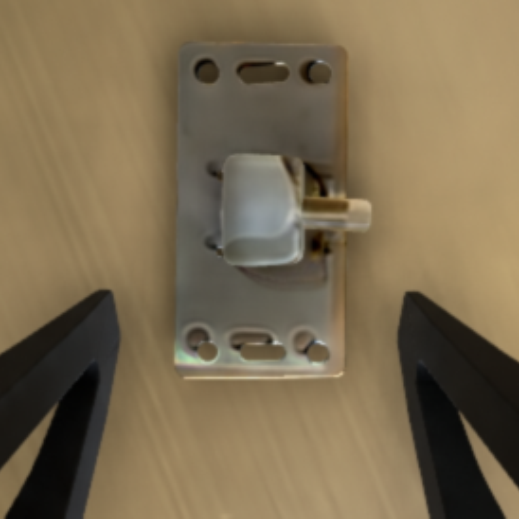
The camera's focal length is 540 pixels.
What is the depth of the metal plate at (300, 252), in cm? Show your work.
Real size ≈ 7.7 cm
Edge pixels: (271, 378), (275, 43)
Size in pixels = sqrt((275 - 271)^2 + (378 - 43)^2) = 335 px
Depth = focal length * real size / size in pixels = 540 * 7.7 / 335 = 12.4 cm
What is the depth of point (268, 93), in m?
0.12
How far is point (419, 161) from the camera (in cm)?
12.8
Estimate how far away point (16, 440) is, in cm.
7.2
